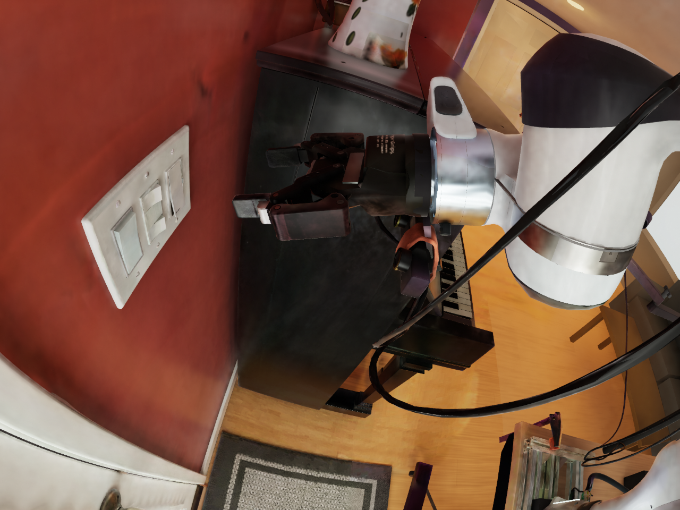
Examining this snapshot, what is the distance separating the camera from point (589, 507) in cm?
35.6

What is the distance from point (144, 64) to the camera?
0.191 m

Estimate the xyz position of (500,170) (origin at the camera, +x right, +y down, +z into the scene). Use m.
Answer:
(0.122, -0.065, 0.217)

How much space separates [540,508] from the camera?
46.6cm

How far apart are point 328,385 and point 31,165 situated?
3.455ft

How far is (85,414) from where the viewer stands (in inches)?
8.76

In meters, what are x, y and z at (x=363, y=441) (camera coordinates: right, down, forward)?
(0.105, 0.826, 1.252)

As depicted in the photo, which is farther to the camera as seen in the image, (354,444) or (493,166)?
(354,444)

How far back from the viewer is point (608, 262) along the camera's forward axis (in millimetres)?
138

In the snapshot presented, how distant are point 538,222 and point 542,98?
0.233ft

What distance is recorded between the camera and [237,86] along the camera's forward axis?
15.79 inches

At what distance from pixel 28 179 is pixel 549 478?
102.3cm

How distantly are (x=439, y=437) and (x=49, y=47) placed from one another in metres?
1.724

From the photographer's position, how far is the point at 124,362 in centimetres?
30.3

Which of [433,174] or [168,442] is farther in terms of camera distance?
[168,442]

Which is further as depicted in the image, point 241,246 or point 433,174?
point 241,246

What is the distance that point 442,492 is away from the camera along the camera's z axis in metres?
1.139
